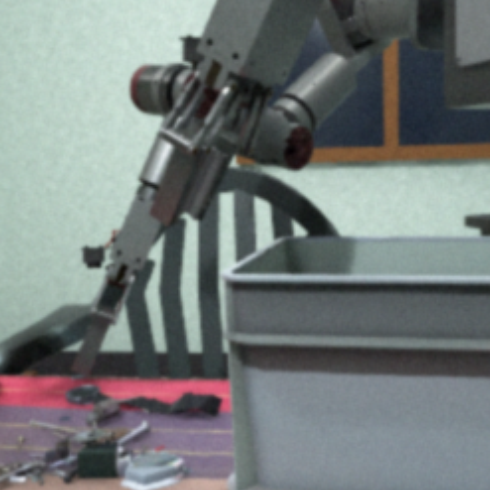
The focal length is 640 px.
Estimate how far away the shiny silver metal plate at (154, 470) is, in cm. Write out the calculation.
True size ≈ 4.6 cm
Endpoints: (125, 478), (184, 462)
Size in pixels = √((184 - 125)² + (478 - 462)²) = 61 px
Depth = focal length · true size / size in pixels = 640 · 4.6 / 61 = 48.3 cm
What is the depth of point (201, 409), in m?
0.62
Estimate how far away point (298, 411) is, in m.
0.47
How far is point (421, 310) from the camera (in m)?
0.44
